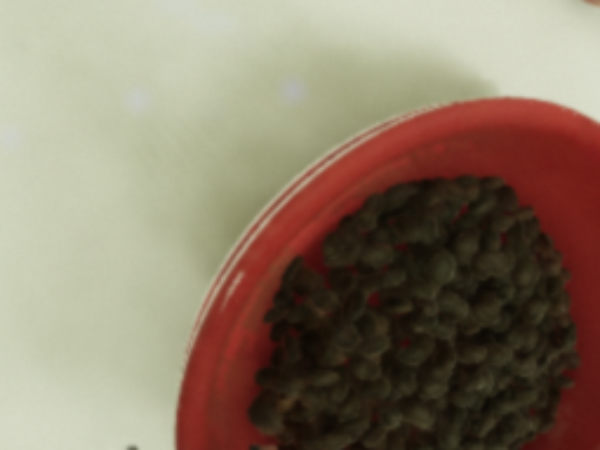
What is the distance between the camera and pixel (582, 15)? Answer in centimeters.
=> 18.4
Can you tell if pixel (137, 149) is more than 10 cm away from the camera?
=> yep
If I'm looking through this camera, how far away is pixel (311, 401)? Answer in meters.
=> 0.149
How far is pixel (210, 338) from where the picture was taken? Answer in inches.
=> 4.2
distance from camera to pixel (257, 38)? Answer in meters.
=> 0.161
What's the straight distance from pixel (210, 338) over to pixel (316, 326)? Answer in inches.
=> 2.2
